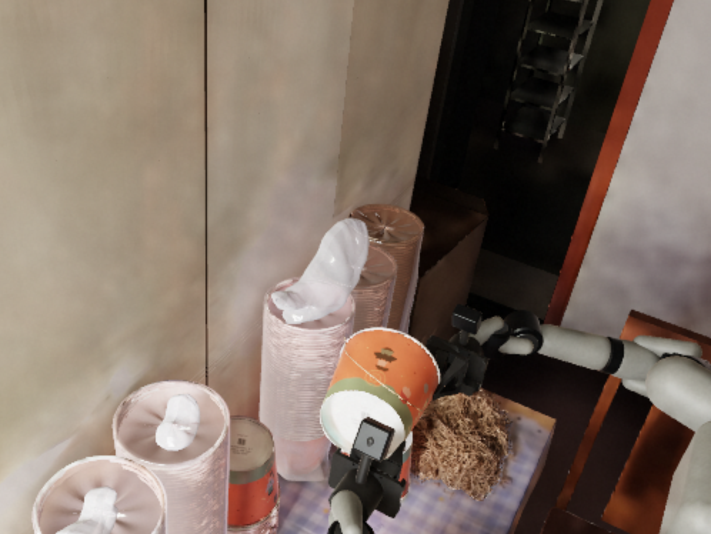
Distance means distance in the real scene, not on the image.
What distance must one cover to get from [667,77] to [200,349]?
196.6cm

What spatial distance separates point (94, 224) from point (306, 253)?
67.2 centimetres

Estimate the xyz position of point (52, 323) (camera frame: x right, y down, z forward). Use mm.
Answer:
(-383, 71, 953)

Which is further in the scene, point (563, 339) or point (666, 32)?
point (666, 32)

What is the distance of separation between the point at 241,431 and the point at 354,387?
39.4cm

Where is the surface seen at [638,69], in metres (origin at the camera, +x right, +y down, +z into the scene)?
(0.943, -0.657, 2.593)

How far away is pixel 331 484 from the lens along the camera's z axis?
1.028 m

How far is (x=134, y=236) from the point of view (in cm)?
104.6

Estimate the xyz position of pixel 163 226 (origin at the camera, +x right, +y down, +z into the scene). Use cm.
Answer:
(-27.8, -5.9, 109.9)

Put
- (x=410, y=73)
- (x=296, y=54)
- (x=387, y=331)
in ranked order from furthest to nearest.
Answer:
1. (x=410, y=73)
2. (x=296, y=54)
3. (x=387, y=331)

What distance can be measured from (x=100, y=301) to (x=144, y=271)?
0.090m

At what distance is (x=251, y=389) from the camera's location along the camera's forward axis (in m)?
1.589

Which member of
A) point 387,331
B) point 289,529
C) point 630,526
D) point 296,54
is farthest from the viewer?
point 630,526

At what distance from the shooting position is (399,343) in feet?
3.759

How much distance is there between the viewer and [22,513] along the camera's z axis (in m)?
1.031

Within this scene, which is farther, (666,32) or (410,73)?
(666,32)

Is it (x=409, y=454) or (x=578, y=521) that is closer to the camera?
(x=409, y=454)

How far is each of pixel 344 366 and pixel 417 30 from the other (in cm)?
90.3

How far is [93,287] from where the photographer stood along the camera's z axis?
100.3 centimetres

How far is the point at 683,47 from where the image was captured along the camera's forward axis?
251.9 centimetres

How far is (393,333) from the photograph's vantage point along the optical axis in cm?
116.0

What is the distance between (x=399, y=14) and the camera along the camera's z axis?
1.593 metres

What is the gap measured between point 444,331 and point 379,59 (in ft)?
4.658
